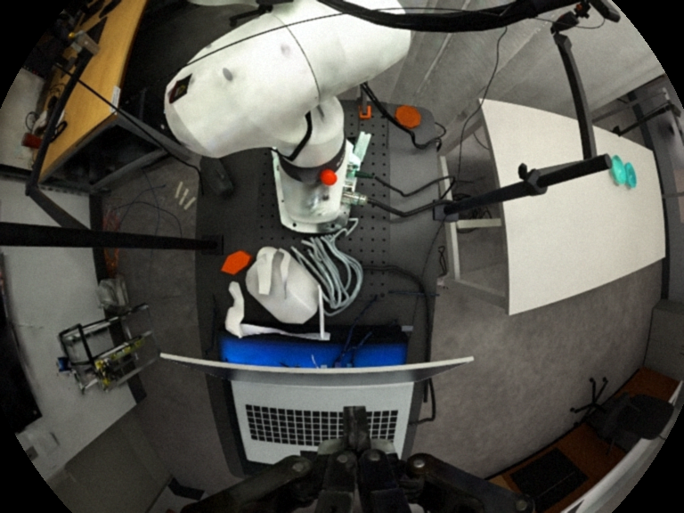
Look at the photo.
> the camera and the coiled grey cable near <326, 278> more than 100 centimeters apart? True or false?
False.
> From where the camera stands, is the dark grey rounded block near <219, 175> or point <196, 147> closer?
point <196, 147>
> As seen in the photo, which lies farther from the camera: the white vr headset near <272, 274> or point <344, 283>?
point <344, 283>
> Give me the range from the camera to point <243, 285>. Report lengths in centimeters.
59.2
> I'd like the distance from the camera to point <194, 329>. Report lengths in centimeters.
145.2
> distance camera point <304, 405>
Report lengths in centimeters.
48.1
